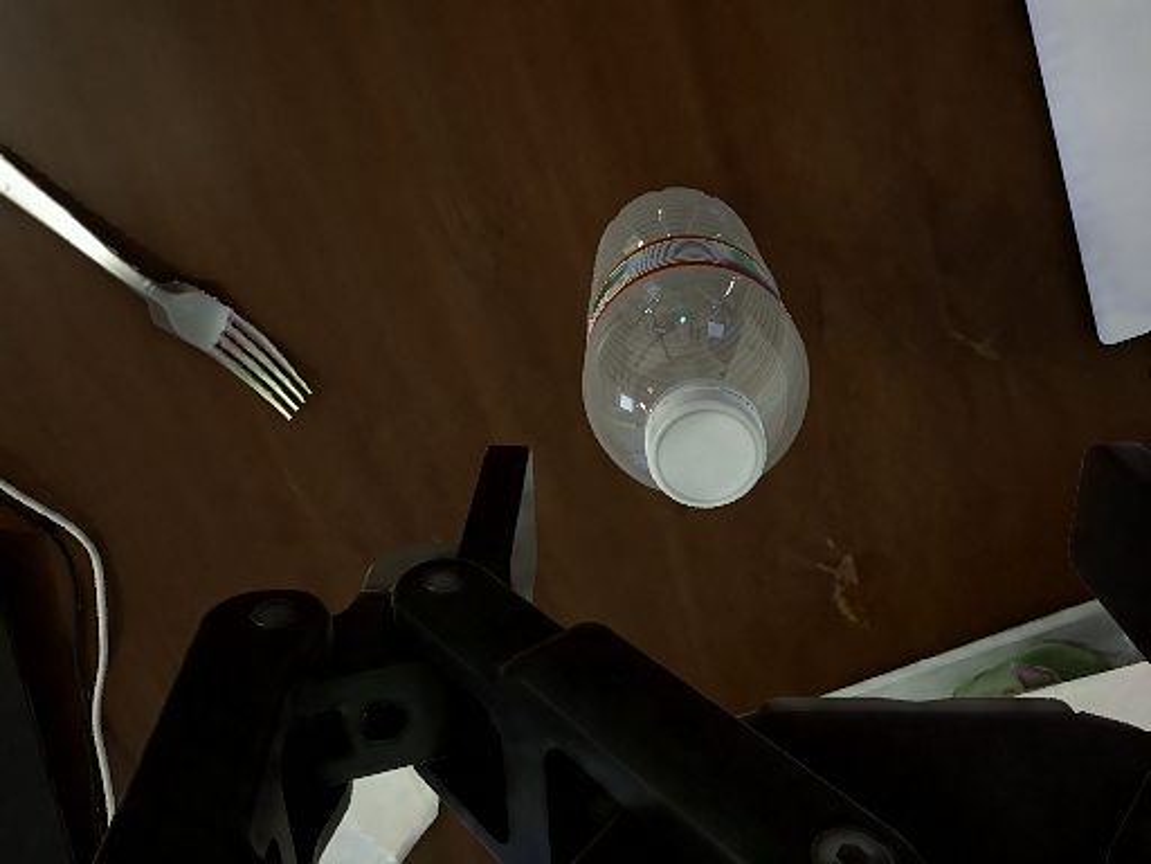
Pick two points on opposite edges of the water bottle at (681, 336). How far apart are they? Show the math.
True size ≈ 5.5 cm
Endpoints: (587, 349), (791, 321)
Apparent size = sqrt((791 - 587)^2 + (349 - 321)^2) = 206 px
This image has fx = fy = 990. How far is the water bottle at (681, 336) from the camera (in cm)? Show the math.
Distance = focal length * true size / apparent size = 990 * 5.5 / 206 = 26.4 cm
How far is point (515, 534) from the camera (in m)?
0.131
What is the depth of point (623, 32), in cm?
37.9
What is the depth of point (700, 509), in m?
0.456
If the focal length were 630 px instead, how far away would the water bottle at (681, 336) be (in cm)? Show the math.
Distance = focal length * true size / apparent size = 630 * 5.5 / 206 = 16.8 cm
